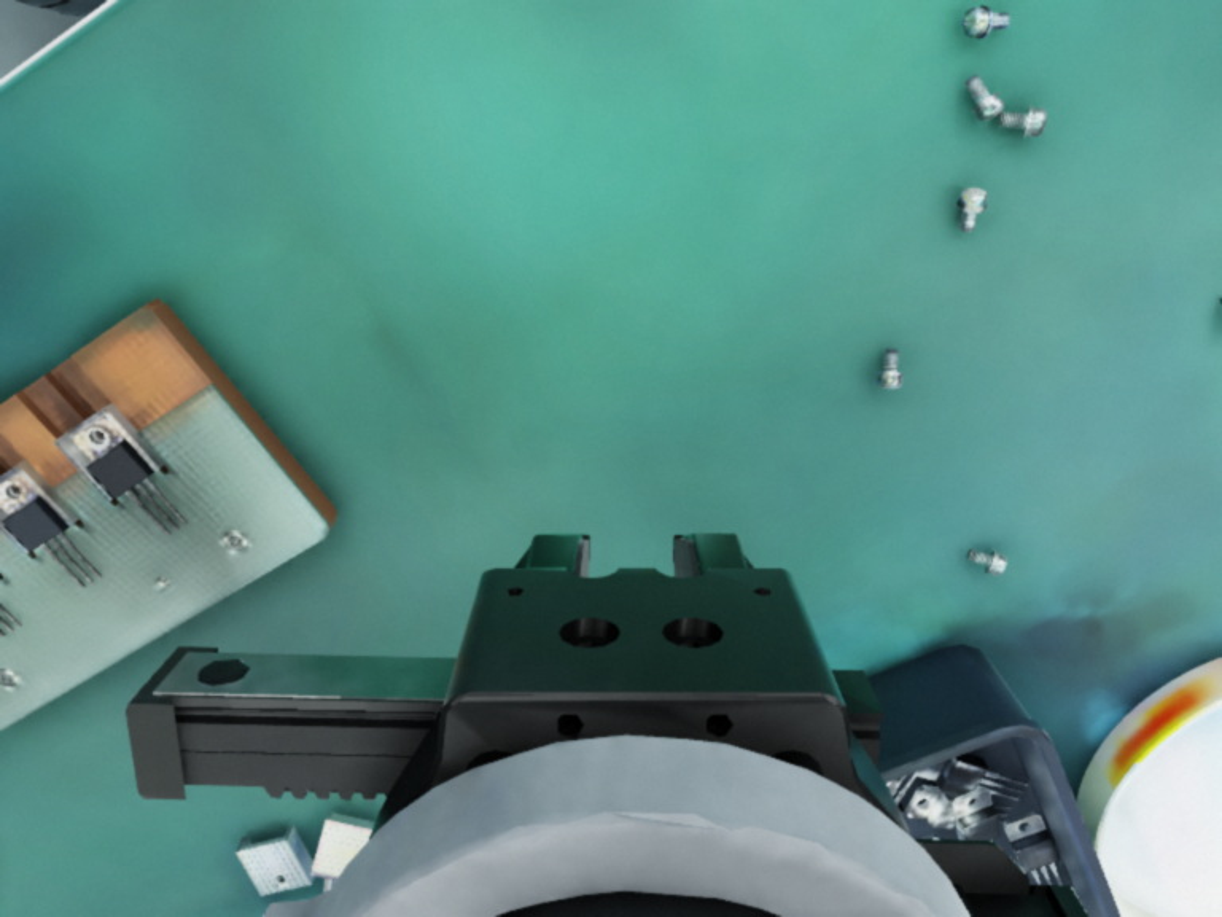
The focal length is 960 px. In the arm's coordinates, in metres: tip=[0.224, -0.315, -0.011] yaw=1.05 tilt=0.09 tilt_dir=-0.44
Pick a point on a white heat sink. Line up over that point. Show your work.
White heat sink: pixel (290, 866)
Where the gripper would land: (622, 475)
Offset right in the picture ≈ -0.089 m
Offset up in the picture ≈ -0.114 m
Picture right, in the arm's axes = (cos(yaw), sin(yaw)) = (cos(1.05), sin(1.05)) = (0.498, 0.867)
Picture up, in the arm's axes = (-sin(yaw), cos(yaw)) = (-0.867, 0.498)
Move = offset right × picture right + offset up × picture up = -0.089 × (0.498, 0.867) + (-0.114) × (-0.867, 0.498) = (0.055, -0.134) m
Goal = tip + move = (0.224, -0.315) + (0.055, -0.134) = (0.279, -0.449) m
Distance to move = √(0.055² + (-0.134)²) = 0.145 m
Lined up before the move (within 0.02 m)? 0.145 ≥ 0.02, so no
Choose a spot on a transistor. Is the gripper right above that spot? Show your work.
Transistor: pixel (26, 522)
Where the gripper would land: (622, 475)
Offset right in the picture ≈ -0.130 m
Offset up in the picture ≈ -0.006 m
Picture right, in the arm's axes = (cos(yaw), sin(yaw)) = (cos(1.05), sin(1.05)) = (0.498, 0.867)
Picture up, in the arm's axes = (-sin(yaw), cos(yaw)) = (-0.867, 0.498)
Move = offset right × picture right + offset up × picture up = -0.130 × (0.498, 0.867) + (-0.006) × (-0.867, 0.498) = (-0.060, -0.116) m
Goal = tip + move = (0.224, -0.315) + (-0.060, -0.116) = (0.164, -0.431) m
Distance to move = √((-0.060)² + (-0.116)²) = 0.131 m
Lined up (within 0.02 m)? 0.131 ≥ 0.02, so no
